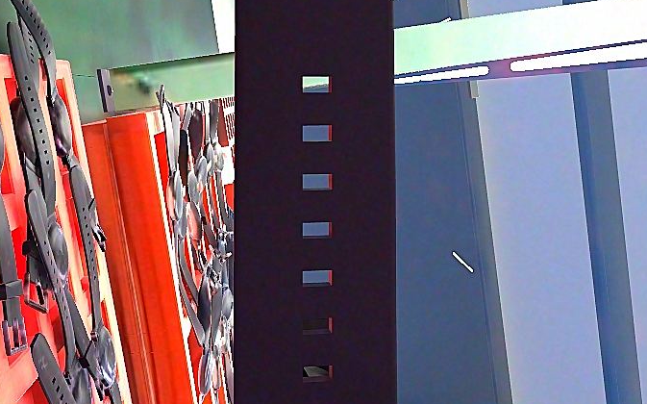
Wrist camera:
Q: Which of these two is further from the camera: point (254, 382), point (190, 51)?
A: point (190, 51)
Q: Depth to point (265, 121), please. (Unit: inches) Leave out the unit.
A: 4.0
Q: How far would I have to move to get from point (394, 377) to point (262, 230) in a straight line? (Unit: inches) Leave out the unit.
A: 1.1
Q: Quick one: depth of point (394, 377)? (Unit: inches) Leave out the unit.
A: 4.3
